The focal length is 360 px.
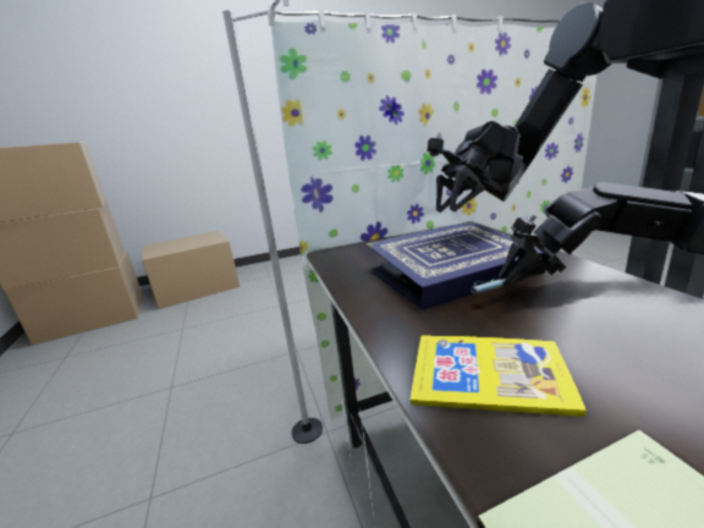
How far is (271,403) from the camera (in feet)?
5.127

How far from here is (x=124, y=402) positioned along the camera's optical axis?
5.553 feet

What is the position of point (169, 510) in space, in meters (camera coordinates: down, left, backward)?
(0.778, 0.570, -1.168)

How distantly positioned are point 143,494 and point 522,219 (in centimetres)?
144.4

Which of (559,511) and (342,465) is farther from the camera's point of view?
(342,465)

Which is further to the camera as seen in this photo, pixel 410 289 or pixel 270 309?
pixel 270 309

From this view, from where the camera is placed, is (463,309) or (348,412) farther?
(348,412)

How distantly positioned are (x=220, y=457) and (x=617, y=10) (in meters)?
1.701

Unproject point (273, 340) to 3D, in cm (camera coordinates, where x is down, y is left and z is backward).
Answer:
(43.0, 43.4, -204.6)

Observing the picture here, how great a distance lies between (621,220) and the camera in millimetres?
606

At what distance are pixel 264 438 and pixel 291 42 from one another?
1330 millimetres

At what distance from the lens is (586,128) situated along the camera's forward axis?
1.295 meters

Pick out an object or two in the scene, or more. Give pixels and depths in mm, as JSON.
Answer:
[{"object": "yellow paperback book", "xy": [494, 370], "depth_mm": 476}]

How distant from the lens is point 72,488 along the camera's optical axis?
1.296m

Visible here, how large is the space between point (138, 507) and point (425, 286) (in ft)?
4.015

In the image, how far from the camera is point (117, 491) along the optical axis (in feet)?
4.125

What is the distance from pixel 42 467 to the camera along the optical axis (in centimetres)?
140.0

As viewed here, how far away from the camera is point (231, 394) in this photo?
5.433 ft
